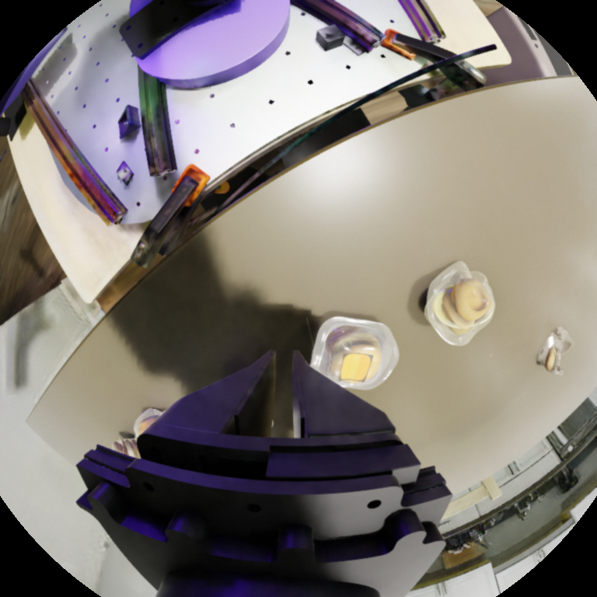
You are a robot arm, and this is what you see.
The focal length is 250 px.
[INFO] Wrist-cam up/down from the gripper's centerline toward pixel <405, 421>: down
[INFO] pixel <315, 31> side-to-side offset from the fingertips: 23 millimetres to the right
[INFO] fingertip offset to pixel <532, 418>: 367 millimetres to the right, 155 millimetres down, 90 millimetres forward
[INFO] pixel <405, 421> sideways distance from gripper: 99 millimetres to the right
[INFO] pixel <315, 31> depth along approach from the jaw tips: 16 millimetres
